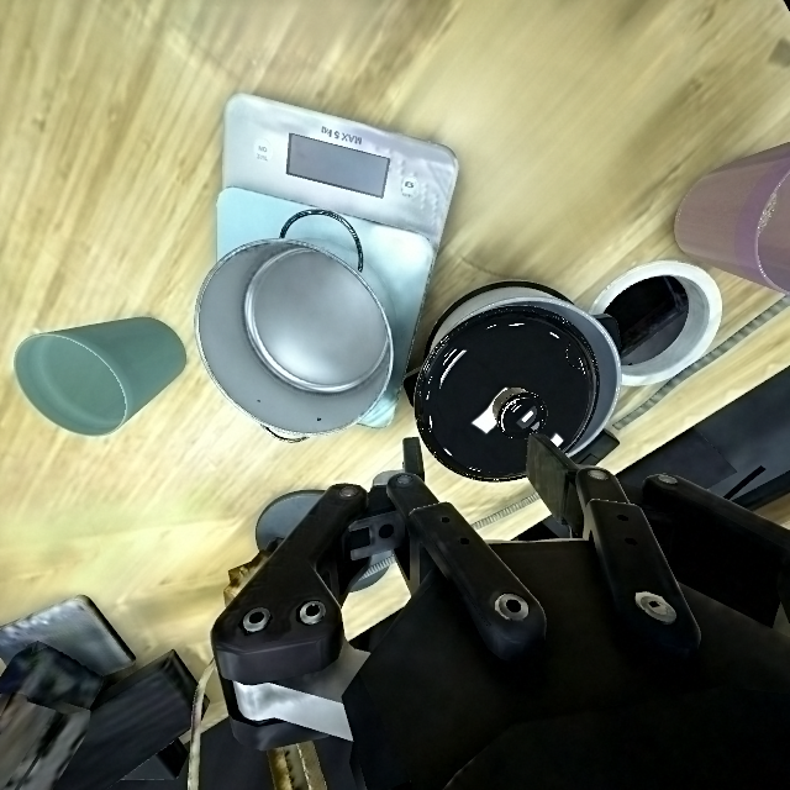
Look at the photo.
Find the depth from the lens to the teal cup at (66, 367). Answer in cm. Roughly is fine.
27 centimeters
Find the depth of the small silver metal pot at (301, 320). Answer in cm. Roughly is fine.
26 centimeters
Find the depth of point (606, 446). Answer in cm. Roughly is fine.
30 centimeters
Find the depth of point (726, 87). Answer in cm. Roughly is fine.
21 centimeters
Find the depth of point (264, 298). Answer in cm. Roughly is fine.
26 centimeters
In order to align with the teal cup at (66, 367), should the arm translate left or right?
left
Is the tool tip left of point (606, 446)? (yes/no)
yes
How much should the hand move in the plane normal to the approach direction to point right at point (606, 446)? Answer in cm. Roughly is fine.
right: 14 centimeters, then down: 5 centimeters
